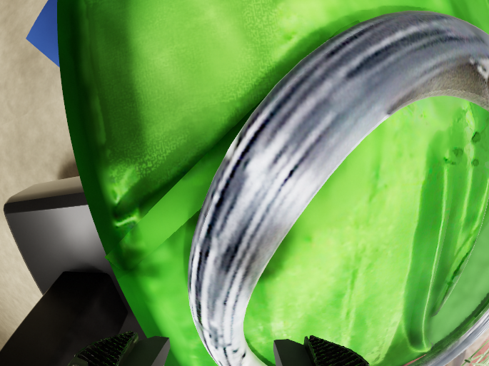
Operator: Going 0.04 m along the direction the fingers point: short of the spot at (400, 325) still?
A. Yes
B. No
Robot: A. Yes
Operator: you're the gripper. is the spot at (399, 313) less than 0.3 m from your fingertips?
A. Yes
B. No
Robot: A. Yes
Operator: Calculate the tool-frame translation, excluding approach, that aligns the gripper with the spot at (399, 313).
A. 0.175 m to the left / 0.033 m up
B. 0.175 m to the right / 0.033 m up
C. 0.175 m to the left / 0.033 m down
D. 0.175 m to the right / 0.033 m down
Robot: D. 0.175 m to the right / 0.033 m down
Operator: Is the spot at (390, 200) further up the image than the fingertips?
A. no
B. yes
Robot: B. yes
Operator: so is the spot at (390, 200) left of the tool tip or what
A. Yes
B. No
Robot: B. No
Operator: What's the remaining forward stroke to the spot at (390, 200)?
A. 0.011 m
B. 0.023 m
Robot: A. 0.011 m
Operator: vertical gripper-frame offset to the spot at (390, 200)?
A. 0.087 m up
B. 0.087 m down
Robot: A. 0.087 m up
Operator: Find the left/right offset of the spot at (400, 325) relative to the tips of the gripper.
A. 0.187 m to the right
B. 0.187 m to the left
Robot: A. 0.187 m to the right
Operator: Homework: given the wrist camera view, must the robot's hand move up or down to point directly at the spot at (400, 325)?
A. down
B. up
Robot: A. down
